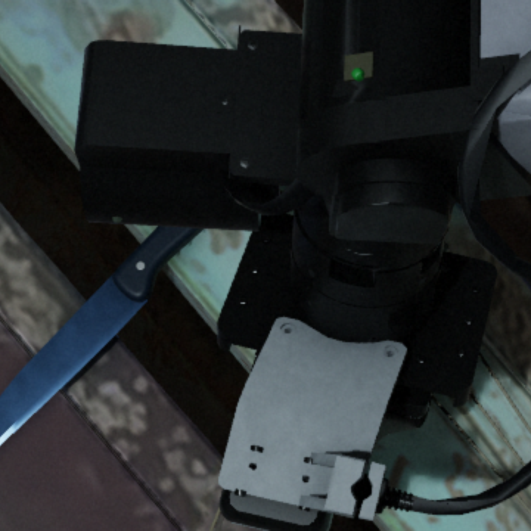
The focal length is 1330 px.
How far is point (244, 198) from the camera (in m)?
0.414
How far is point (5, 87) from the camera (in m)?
1.143
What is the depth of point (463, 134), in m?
0.355
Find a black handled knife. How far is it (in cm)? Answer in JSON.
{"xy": [164, 245], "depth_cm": 65.7}
